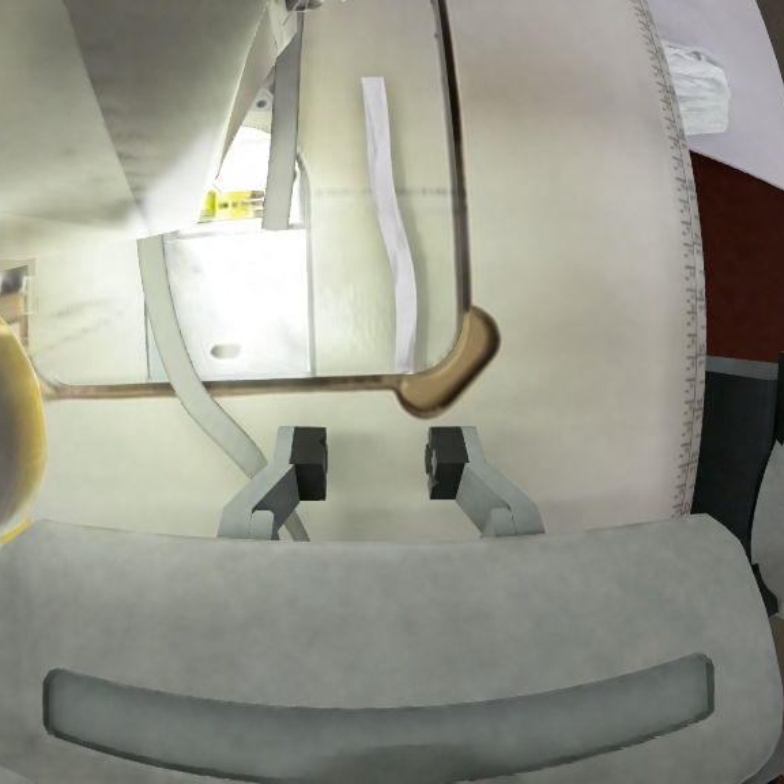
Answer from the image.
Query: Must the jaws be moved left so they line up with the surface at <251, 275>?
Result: yes
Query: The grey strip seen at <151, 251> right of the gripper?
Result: no
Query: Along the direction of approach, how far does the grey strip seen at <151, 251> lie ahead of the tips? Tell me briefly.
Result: That'd be 53 mm.
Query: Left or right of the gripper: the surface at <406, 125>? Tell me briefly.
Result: Right, that's it.
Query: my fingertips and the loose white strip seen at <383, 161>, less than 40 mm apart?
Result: no
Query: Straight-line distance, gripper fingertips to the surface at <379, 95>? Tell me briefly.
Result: About 127 mm.
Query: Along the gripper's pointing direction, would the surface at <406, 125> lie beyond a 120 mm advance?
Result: no
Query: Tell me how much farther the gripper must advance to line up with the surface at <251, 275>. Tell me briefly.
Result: Close to 50 mm.
